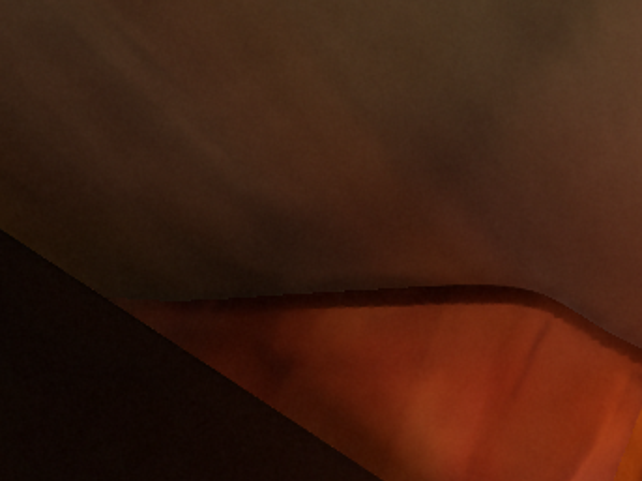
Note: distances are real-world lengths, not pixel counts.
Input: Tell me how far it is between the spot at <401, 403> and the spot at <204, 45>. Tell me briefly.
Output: About 20 cm apart.
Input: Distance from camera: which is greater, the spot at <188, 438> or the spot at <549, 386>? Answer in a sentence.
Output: The spot at <549, 386> is more distant.
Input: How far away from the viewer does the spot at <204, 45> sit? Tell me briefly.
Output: About 26 cm.
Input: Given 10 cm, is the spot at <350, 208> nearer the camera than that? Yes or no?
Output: No.
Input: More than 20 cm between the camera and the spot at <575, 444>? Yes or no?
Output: Yes.
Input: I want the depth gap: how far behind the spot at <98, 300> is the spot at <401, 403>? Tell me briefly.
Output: By about 21 cm.
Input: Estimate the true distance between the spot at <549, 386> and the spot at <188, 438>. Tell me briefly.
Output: Roughly 20 cm.
